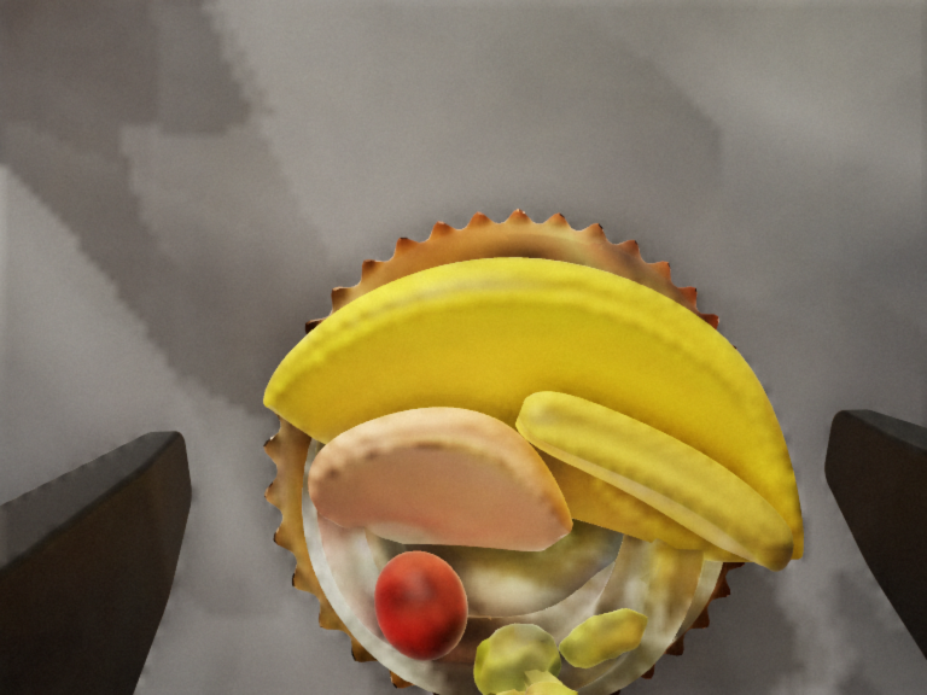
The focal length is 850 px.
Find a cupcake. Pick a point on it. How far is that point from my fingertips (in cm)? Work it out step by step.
Where the fingertips would meet: at (514, 458), depth ≈ 11.4 cm
Cupcake: at (497, 509), depth ≈ 8.9 cm
Forward = object depth − fingertip depth = 8.9 − 11.4 = -2.5 cm
Right of the fingertips ≈ -0.3 cm
Down from the fingertips ≈ 0.2 cm
Total distance = √(forward² + right² + down²) = √((-2.5)² + (-0.3)² + 0.2²) = 2.5 cm
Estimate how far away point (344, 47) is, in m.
0.151
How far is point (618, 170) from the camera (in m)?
0.153
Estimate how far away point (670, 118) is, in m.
0.154
